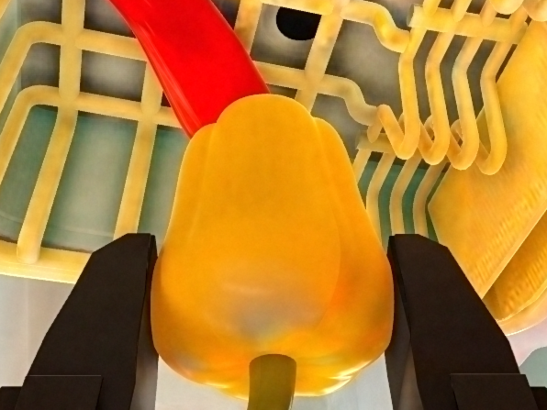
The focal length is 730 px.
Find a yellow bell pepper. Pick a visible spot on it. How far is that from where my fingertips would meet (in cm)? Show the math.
Where the fingertips would meet: pixel (271, 270), depth ≈ 14.8 cm
Yellow bell pepper: pixel (248, 290), depth ≈ 12.1 cm
Forward = object depth − fingertip depth = 12.1 − 14.8 = -2.7 cm
Right of the fingertips ≈ -0.4 cm
Down from the fingertips ≈ -0.1 cm
Straight-line distance = √(forward² + right² + down²) = √((-2.7)² + (-0.4)² + (-0.1)²) = 2.7 cm
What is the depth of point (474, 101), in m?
0.245
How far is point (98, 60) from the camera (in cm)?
23.5
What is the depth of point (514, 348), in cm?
25.1
